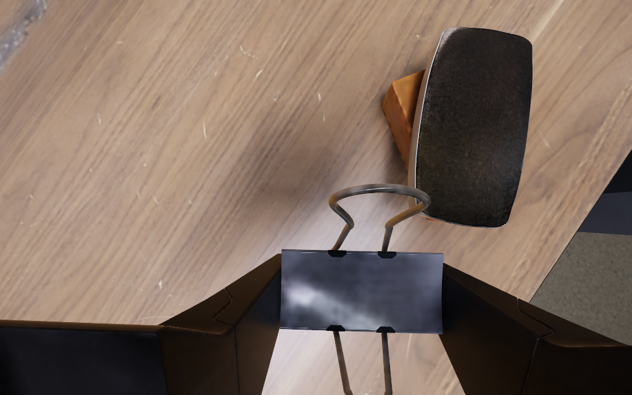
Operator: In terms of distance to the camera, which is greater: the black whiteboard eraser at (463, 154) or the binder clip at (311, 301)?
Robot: It's the black whiteboard eraser.
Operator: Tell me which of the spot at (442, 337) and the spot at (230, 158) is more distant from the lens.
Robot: My answer is the spot at (230, 158).
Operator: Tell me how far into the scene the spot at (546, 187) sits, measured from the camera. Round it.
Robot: Around 22 cm.
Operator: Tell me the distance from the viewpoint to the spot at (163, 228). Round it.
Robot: It's 23 cm away.
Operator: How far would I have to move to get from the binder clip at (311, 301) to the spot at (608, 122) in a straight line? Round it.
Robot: About 28 cm.
